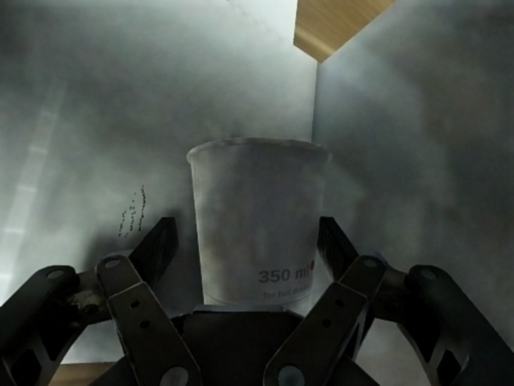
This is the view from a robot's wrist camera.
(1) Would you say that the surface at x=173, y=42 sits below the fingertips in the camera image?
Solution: no
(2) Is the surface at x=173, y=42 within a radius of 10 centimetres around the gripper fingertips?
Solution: no
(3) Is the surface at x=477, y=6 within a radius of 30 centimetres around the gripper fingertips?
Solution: yes
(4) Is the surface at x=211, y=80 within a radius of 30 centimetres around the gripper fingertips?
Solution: yes
